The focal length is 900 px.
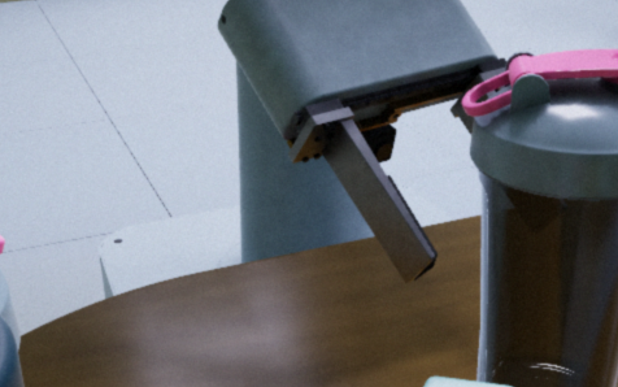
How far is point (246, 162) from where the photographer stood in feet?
3.46

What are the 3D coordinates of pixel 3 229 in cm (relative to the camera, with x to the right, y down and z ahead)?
(-71.9, 8.4, 208.1)

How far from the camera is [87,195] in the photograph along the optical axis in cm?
224.9

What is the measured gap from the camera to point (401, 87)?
0.52 meters

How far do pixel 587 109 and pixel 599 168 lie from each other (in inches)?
1.09

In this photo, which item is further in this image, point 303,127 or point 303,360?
point 303,360

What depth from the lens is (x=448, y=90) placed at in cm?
55.6

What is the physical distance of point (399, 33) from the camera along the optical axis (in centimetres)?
53.2

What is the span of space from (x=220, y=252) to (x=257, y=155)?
24.0cm

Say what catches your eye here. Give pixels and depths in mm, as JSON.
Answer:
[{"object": "smoky shaker", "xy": [570, 309], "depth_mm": 423}]

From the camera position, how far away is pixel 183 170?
93.87 inches

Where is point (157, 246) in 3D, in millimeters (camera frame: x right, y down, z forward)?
(-212, 74, 1248)

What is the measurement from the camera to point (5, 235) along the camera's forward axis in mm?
2049

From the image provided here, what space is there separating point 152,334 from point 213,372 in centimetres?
6.0

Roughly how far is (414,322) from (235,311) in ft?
0.39

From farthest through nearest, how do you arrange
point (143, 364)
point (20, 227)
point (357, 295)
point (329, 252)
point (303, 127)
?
point (20, 227) > point (329, 252) > point (357, 295) > point (143, 364) > point (303, 127)

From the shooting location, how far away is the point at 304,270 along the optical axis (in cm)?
64.9

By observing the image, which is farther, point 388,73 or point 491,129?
point 388,73
